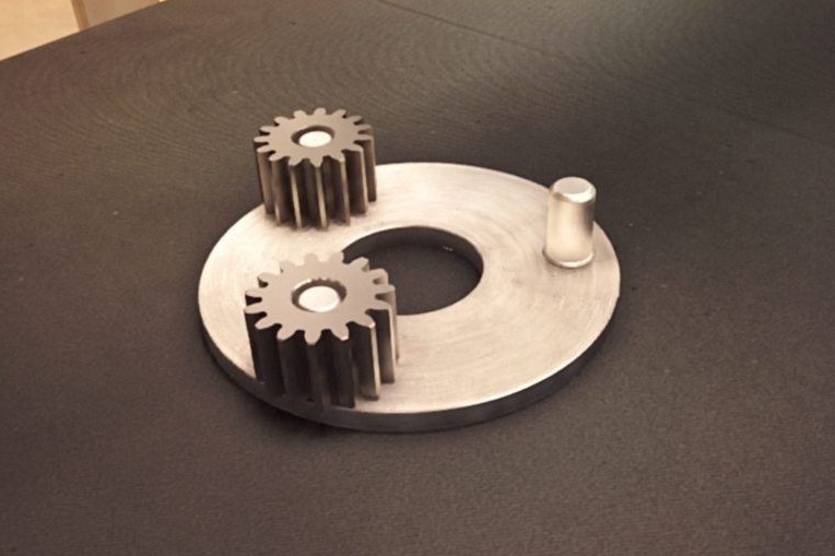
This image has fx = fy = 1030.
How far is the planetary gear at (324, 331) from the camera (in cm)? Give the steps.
True size ≈ 4.2 cm
Edges: (249, 344), (396, 319)
Apparent size = √((396 - 249)² + (344 - 319)²) = 149 px
Distance = focal length × true size / apparent size = 1030 × 4.2 / 149 = 29.0 cm
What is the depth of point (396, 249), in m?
0.362
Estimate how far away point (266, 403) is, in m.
0.303
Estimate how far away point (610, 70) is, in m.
0.463
